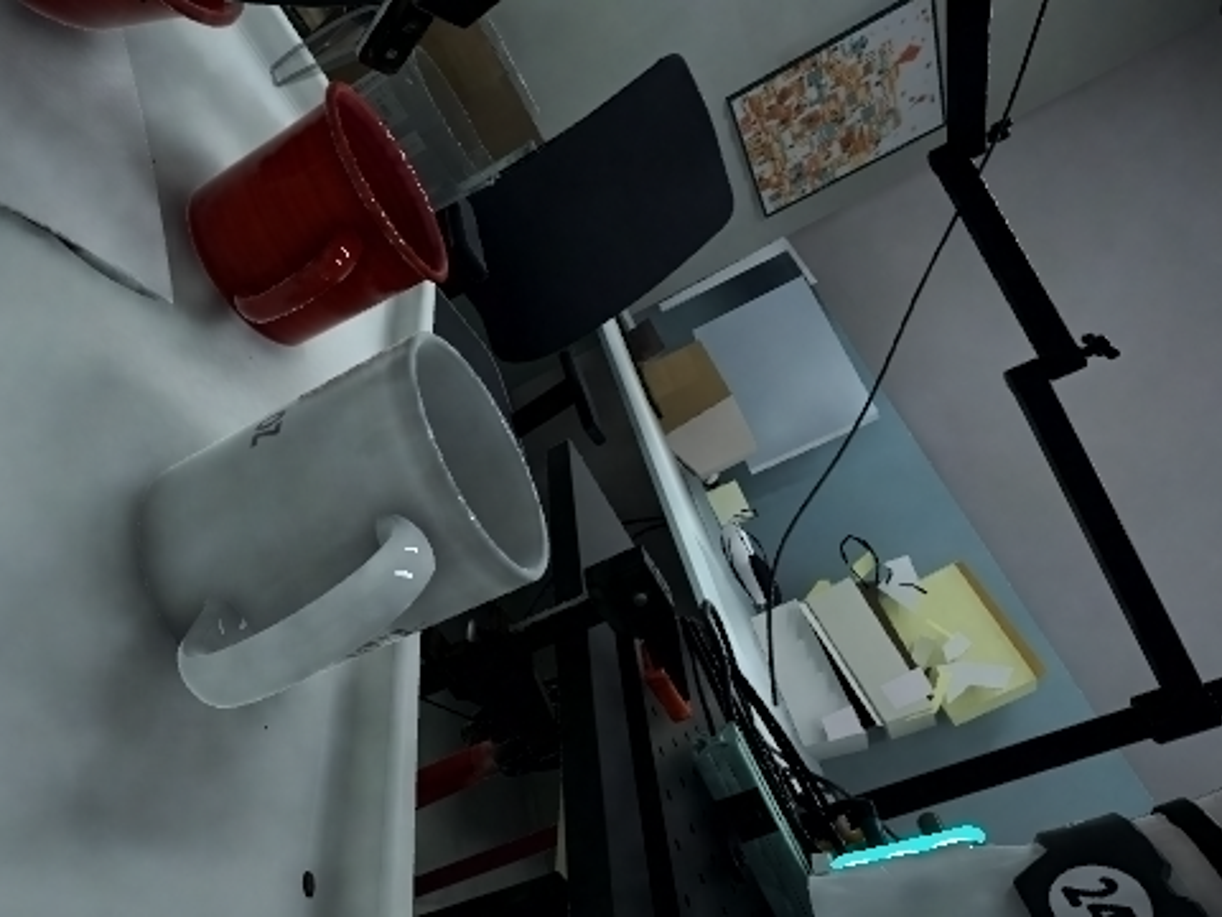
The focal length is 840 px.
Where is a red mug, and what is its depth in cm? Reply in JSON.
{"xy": [350, 215], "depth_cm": 32.7}
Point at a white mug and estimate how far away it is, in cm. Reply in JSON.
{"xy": [278, 579], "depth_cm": 22.7}
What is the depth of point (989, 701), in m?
1.661
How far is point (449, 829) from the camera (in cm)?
177.6
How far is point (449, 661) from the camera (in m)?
0.422
